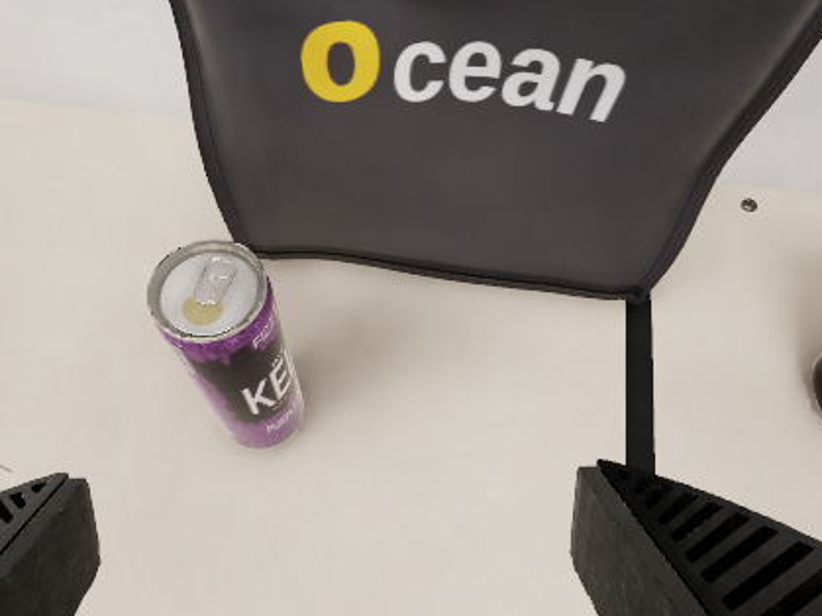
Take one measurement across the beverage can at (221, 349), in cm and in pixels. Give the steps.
Physical span ≈ 5.3 cm
Edge pixels: (183, 368), (280, 320)
Span in the image = sqrt((280 - 183)^2 + (368 - 320)^2) = 108 px
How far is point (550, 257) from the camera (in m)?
0.41
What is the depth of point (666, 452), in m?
0.40
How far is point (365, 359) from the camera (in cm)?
43.1
